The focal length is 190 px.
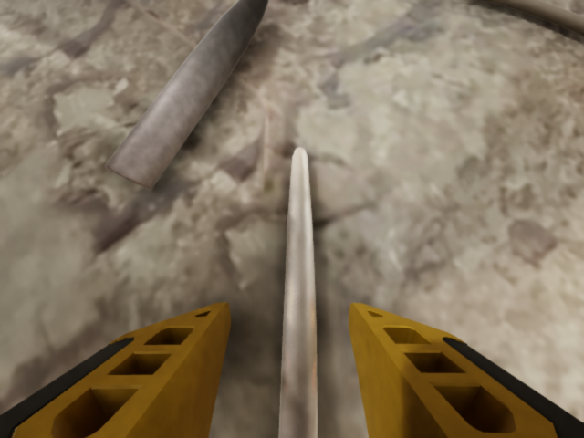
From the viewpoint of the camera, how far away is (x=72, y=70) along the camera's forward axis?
5.32 inches

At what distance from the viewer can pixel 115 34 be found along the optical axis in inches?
5.57

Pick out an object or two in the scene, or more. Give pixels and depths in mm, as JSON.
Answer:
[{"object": "tapered grey rod", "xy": [182, 94], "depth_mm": 104}]

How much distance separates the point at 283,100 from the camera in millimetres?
129

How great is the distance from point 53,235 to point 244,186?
115 millimetres

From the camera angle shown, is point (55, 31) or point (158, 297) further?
point (55, 31)

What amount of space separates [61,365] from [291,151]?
169 millimetres

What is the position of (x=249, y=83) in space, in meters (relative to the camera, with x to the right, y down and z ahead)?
(-0.030, -0.095, 0.133)

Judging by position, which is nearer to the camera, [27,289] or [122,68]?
[27,289]

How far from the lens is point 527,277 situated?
0.103 m

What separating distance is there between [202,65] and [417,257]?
16.3 centimetres

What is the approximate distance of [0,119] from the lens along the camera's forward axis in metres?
0.128

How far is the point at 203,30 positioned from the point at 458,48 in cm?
18.7

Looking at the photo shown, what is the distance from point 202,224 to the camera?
0.365ft

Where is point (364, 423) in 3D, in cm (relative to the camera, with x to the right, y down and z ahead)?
(3.5, 9.8, 9.0)

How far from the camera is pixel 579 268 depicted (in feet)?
0.339

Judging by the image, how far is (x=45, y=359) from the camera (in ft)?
0.320
